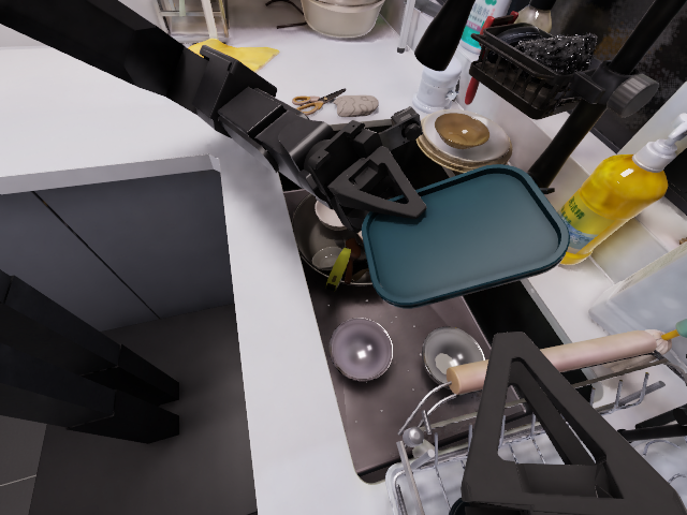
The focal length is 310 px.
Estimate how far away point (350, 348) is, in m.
0.62
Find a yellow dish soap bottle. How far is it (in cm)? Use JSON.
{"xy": [619, 179], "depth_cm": 42.6}
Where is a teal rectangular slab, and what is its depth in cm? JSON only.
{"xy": [465, 234], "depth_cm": 24.7}
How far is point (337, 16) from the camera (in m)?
0.95
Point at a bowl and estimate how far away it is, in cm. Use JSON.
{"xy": [355, 336], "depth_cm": 62.9}
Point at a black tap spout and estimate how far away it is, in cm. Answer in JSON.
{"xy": [450, 21], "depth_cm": 37.4}
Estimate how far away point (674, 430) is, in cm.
29.6
